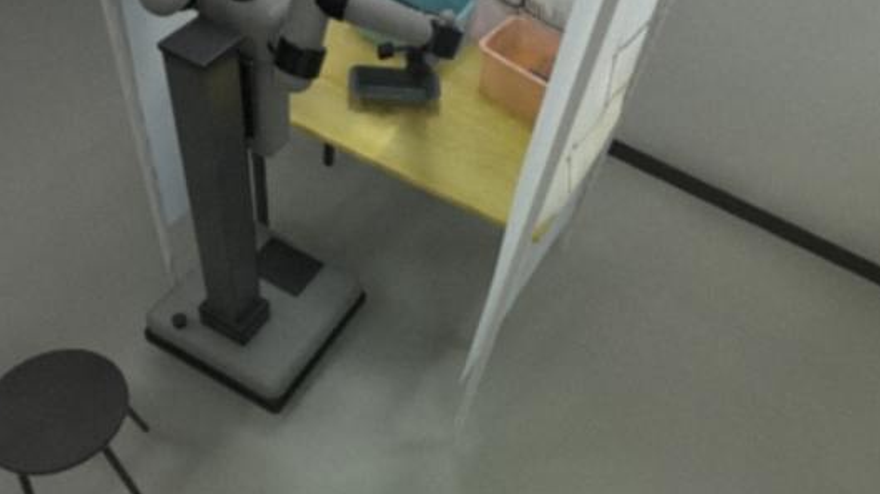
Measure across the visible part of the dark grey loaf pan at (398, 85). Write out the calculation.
True size ≈ 25.6 cm
Edges: (348, 84), (440, 90)
Size in the image = √((440 − 348)² + (90 − 84)²) = 92 px
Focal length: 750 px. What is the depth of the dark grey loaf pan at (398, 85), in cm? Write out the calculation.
Depth = focal length × true size ÷ size in the image = 750 × 25.6 ÷ 92 = 208.7 cm
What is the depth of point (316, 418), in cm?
226.6
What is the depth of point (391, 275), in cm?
265.1
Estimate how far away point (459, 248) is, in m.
2.787
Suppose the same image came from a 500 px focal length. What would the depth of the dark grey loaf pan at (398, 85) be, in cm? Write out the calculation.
Depth = focal length × true size ÷ size in the image = 500 × 25.6 ÷ 92 = 139.1 cm
